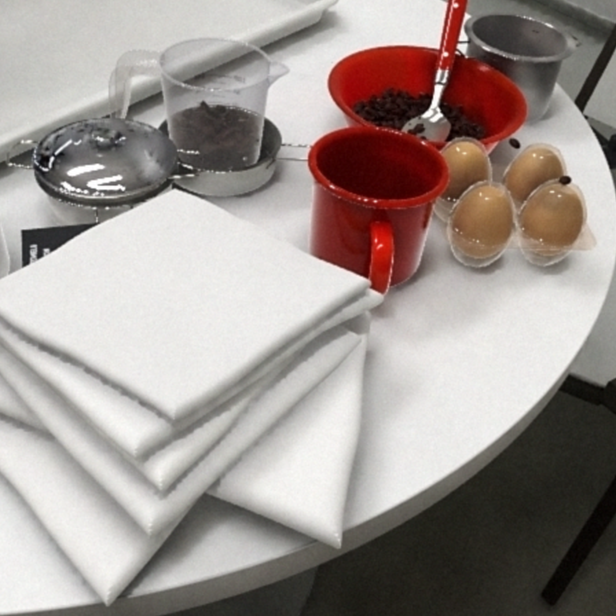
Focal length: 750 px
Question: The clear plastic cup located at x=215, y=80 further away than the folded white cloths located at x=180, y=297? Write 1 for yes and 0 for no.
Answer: 1

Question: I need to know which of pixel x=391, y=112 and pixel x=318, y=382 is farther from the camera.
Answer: pixel x=391, y=112

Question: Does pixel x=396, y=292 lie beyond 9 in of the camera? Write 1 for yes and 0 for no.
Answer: 1

